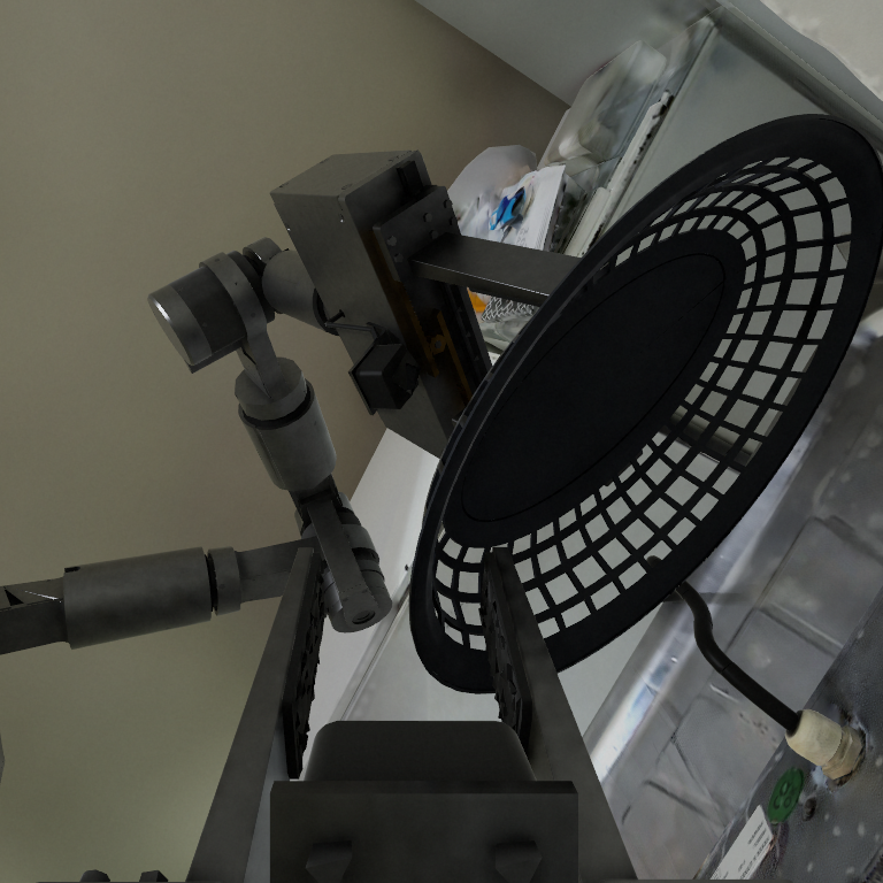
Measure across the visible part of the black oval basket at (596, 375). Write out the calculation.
Actual size ≈ 23.2 cm
Edges: (426, 670), (869, 138)
Size in pixels = √((869 - 426)² + (670 - 138)²) = 692 px
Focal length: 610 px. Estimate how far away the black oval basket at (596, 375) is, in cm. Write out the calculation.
Depth = focal length × actual size / size in pixels = 610 × 23.2 / 692 = 20.5 cm
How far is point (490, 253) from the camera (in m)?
0.243
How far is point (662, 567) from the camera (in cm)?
24.1
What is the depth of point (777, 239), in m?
1.129
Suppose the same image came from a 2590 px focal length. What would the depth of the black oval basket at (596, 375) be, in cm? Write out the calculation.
Depth = focal length × actual size / size in pixels = 2590 × 23.2 / 692 = 86.8 cm
